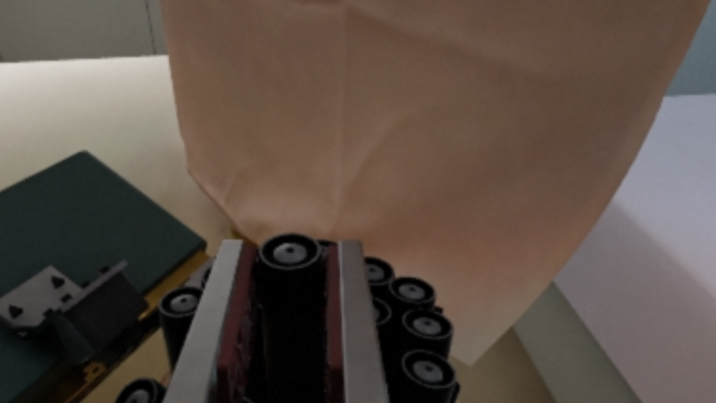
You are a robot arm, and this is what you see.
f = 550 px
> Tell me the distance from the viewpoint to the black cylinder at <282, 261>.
11.6 centimeters from the camera.
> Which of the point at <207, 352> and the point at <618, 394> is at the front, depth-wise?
The closer one is the point at <207, 352>.
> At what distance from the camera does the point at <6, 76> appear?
75.6 centimeters from the camera.
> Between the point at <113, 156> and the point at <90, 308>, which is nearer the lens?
Going with the point at <90, 308>.
